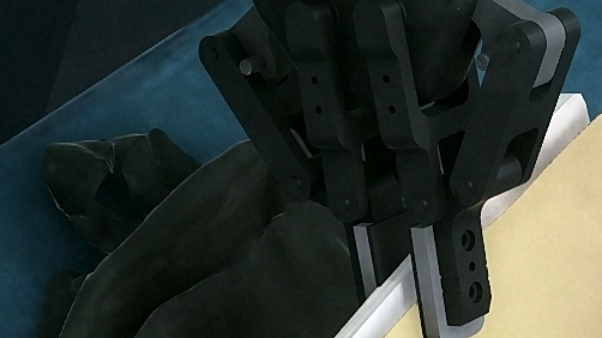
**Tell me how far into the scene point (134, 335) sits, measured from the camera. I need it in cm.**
Around 97.4 cm

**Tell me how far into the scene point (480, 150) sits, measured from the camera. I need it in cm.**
Around 82.6 cm

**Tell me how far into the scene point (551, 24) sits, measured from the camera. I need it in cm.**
Around 81.3 cm

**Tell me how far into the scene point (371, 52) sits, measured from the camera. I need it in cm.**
Around 83.4 cm

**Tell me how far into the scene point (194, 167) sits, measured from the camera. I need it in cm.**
Around 102.5 cm

